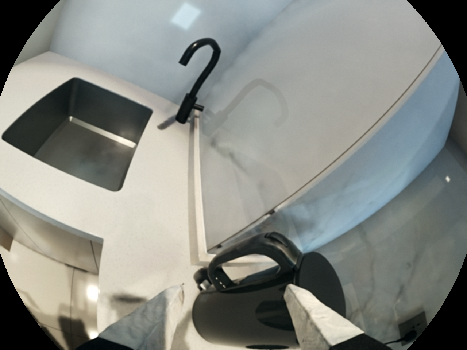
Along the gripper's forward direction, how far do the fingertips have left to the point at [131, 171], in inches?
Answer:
10.3 in
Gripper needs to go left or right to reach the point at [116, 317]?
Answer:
left
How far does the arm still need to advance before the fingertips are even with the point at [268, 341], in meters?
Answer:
0.057 m
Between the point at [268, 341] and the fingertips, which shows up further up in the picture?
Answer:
the fingertips
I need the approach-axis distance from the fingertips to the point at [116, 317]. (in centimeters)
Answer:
8.3 cm
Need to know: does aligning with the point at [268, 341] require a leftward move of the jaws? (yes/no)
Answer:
no
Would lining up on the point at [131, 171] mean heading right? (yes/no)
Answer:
no
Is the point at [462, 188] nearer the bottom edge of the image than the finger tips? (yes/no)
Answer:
no
